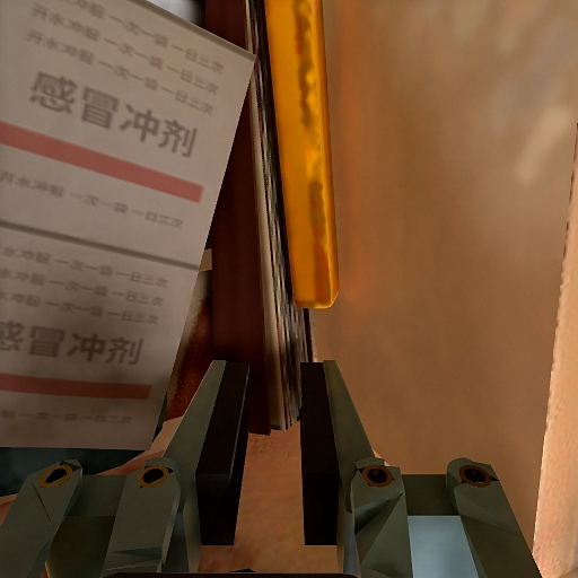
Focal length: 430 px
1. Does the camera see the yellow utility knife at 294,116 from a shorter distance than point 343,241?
Yes
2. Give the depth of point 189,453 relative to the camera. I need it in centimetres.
9.8 cm
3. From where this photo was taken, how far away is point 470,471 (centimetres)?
8.7 cm
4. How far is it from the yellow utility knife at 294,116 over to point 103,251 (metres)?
0.070 m
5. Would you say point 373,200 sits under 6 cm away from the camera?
No
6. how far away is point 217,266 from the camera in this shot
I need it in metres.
0.150 m
